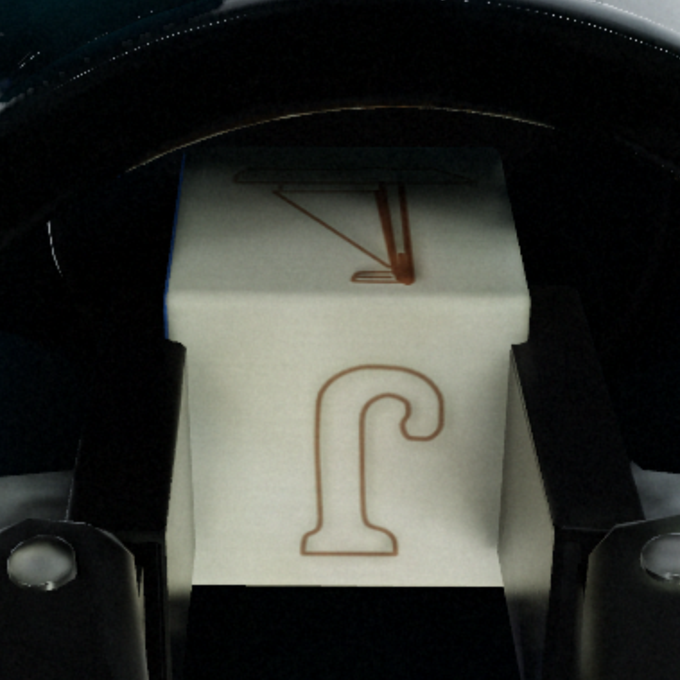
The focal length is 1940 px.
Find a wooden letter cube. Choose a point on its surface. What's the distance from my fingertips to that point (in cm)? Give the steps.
Where the fingertips would meet: at (341, 375), depth ≈ 17.3 cm
Wooden letter cube: at (352, 409), depth ≈ 16.1 cm
Ahead = object depth - fingertip depth = 16.1 - 17.3 = -1.2 cm
Right of the fingertips ≈ 0.1 cm
Down from the fingertips ≈ 0.2 cm
Straight-line distance = √(ahead² + right² + down²) = √((-1.2)² + 0.1² + 0.2²) = 1.2 cm
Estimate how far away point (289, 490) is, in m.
0.165
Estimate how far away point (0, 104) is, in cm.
14.9
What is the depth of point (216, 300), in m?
0.156
